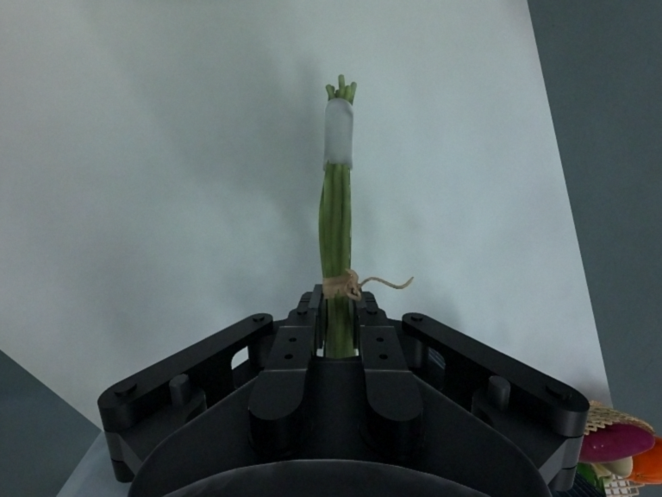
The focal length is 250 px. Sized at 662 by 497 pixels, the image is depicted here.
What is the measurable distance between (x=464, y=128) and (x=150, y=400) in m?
0.335

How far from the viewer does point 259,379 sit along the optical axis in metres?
0.063

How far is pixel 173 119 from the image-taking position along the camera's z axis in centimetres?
21.3

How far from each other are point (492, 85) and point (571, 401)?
32.4cm

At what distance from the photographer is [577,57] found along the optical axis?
1157 millimetres

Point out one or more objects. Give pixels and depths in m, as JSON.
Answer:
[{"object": "purple eggplant", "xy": [606, 440], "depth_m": 0.353}]

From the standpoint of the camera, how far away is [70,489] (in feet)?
1.366

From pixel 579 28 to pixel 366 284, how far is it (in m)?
1.692

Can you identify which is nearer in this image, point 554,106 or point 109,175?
point 109,175

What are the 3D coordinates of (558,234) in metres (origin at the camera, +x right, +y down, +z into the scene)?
(0.310, -0.019, 0.347)

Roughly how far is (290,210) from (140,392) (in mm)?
199

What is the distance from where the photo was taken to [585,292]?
1.268 feet

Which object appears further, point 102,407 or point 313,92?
point 313,92

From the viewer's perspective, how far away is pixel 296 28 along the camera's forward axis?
220 millimetres

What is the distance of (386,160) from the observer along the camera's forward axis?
0.265 meters

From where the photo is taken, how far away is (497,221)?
0.317 m

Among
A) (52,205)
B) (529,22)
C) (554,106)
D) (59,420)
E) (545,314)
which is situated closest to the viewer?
(52,205)

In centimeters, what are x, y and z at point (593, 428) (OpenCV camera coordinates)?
(36.8, 25.2, 35.6)
